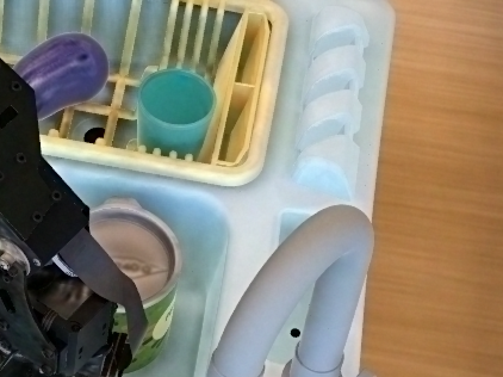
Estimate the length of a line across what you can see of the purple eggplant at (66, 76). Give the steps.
Actual span ≈ 3.8 cm
Opposite edges: (48, 39), (80, 103)
Apparent span = sqrt((80 - 48)^2 + (103 - 39)^2) = 72 px
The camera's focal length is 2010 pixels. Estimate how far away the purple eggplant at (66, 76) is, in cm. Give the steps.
Distance = focal length * actual span / apparent span = 2010 * 3.8 / 72 = 106.1 cm
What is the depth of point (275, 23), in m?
1.074
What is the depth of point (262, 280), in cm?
76.0
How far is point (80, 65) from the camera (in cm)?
107.0
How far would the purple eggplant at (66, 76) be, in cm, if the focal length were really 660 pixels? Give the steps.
Distance = focal length * actual span / apparent span = 660 * 3.8 / 72 = 34.8 cm
